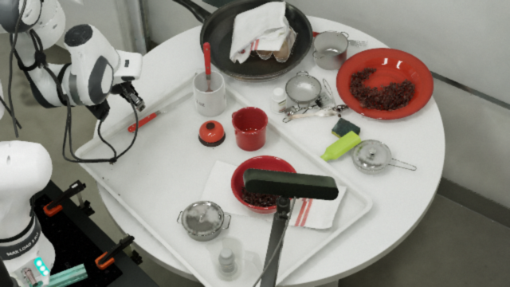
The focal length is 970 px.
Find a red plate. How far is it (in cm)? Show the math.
Location: (414, 71)
Edge pixels: (336, 83), (433, 83)
Apparent size = 433 - 336 = 97 px
Actual size: about 25.6 cm
Depth = focal length * actual size / apparent size = 970 * 25.6 / 97 = 256.0 cm
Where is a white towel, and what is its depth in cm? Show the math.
Location: (260, 35)
Edge pixels: (231, 41), (287, 21)
Apparent size = sqrt((287 - 231)^2 + (41 - 21)^2) = 59 px
Actual size: about 16.9 cm
Depth = focal length * actual size / apparent size = 970 * 16.9 / 59 = 277.8 cm
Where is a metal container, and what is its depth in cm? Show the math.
Location: (326, 57)
Edge pixels: (328, 70), (331, 30)
Apparent size = sqrt((331 - 328)^2 + (70 - 30)^2) = 40 px
Actual size: about 11.2 cm
Depth = focal length * actual size / apparent size = 970 * 11.2 / 40 = 271.6 cm
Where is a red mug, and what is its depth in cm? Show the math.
Location: (254, 127)
Edge pixels: (249, 106), (249, 151)
Apparent size = 151 - 106 = 45 px
Actual size: about 11.3 cm
Depth = focal length * actual size / apparent size = 970 * 11.3 / 45 = 243.6 cm
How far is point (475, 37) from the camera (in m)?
2.67
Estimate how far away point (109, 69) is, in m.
2.23
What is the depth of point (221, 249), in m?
2.21
